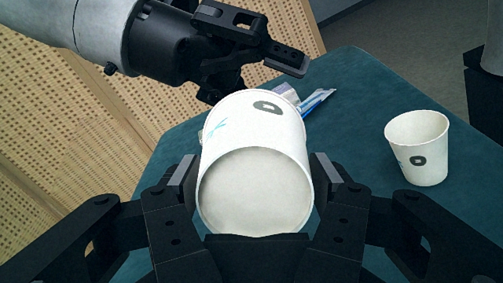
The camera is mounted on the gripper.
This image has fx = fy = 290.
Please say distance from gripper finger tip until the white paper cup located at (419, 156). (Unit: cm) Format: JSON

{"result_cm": 28.6}

